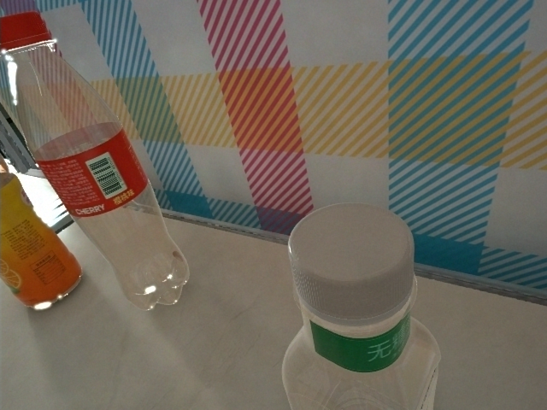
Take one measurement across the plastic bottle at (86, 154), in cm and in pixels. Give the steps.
Actual size ≈ 21.8 cm
Endpoints: (13, 41), (179, 298)
Size in pixels = √((179 - 13)² + (298 - 41)²) = 306 px
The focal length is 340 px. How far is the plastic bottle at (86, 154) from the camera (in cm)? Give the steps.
Depth = focal length · actual size / size in pixels = 340 · 21.8 / 306 = 24.2 cm
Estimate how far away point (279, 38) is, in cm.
29.8
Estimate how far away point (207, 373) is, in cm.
25.2
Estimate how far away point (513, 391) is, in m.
0.204
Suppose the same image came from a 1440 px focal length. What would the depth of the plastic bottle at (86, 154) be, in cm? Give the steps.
Depth = focal length · actual size / size in pixels = 1440 · 21.8 / 306 = 102.6 cm
